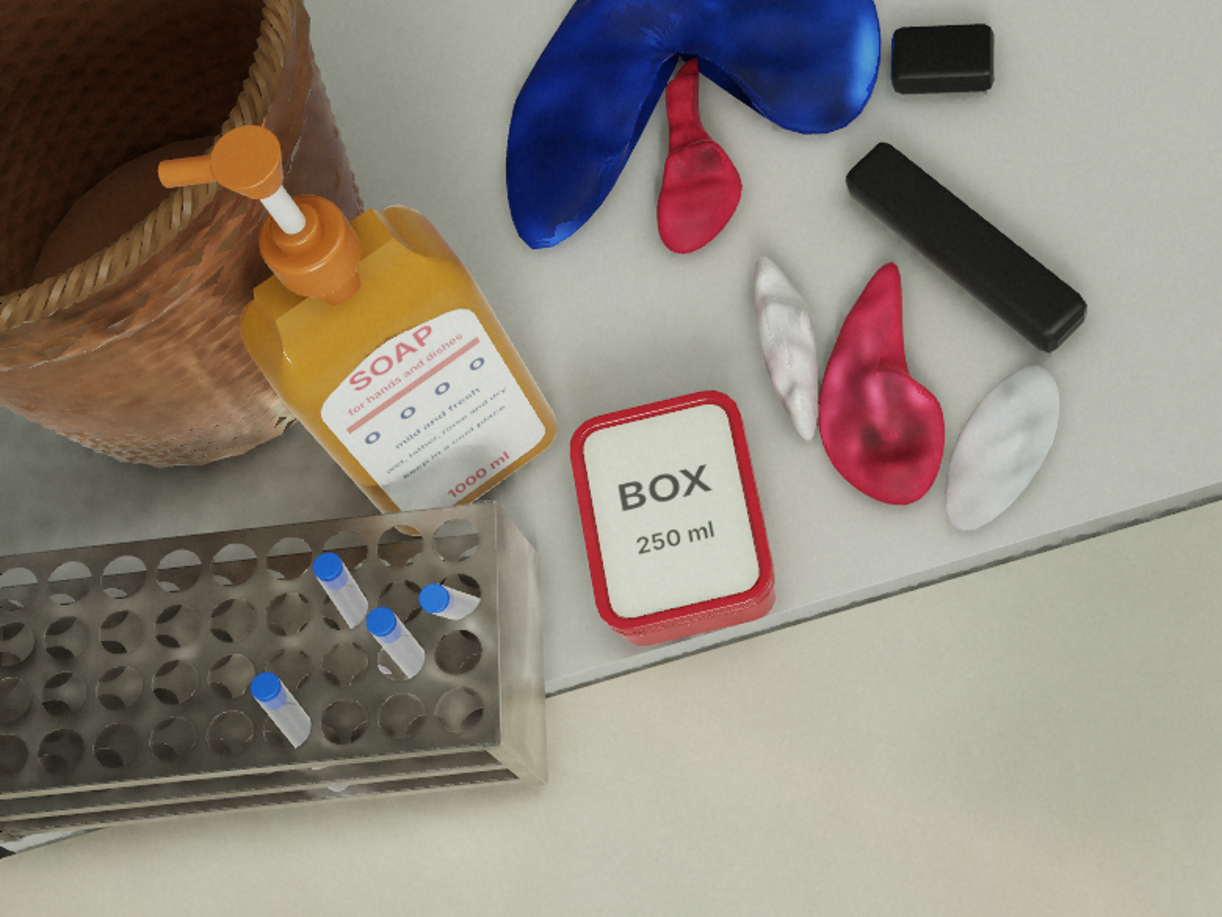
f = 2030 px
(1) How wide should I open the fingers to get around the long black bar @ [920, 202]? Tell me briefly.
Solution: Close to 3.3 centimetres.
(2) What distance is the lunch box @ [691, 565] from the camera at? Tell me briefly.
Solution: About 94.1 centimetres.
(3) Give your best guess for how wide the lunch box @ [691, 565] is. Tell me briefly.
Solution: Best guess: 8.4 centimetres.
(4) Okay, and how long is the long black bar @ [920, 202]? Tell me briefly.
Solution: Around 14.1 centimetres long.
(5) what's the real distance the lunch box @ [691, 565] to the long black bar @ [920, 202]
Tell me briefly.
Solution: Straight line: 21.8 centimetres.
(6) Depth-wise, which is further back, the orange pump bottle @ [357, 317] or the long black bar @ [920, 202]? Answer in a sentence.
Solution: The long black bar is further.
